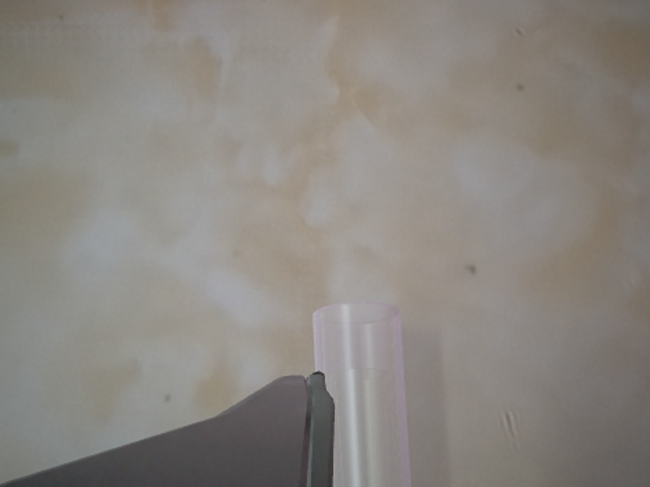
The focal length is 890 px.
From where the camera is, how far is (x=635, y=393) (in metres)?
0.159

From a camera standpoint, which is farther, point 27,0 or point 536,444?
point 27,0

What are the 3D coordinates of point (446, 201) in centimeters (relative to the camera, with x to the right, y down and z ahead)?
(2.3, -0.8, 17.0)

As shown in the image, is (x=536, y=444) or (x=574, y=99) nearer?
(x=536, y=444)

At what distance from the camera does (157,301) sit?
16.0 cm

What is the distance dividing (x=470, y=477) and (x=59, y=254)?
0.276 feet

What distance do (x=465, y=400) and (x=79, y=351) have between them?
0.069 m

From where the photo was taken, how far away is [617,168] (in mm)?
174

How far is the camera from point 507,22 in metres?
0.184

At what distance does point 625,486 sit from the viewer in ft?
0.502

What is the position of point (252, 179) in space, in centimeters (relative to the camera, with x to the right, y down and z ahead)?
(-1.4, -1.2, 17.0)

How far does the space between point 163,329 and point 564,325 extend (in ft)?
0.238

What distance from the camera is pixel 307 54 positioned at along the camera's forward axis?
0.180 metres

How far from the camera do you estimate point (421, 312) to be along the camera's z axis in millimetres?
162

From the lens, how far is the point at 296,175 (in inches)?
6.71

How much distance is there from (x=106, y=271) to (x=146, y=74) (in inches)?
1.66

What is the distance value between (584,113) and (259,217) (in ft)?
0.223

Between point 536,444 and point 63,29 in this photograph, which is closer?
point 536,444

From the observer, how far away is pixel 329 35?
0.182 m

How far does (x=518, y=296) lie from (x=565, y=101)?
0.139ft

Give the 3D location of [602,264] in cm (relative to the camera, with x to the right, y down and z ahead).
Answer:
(5.1, 0.4, 16.7)
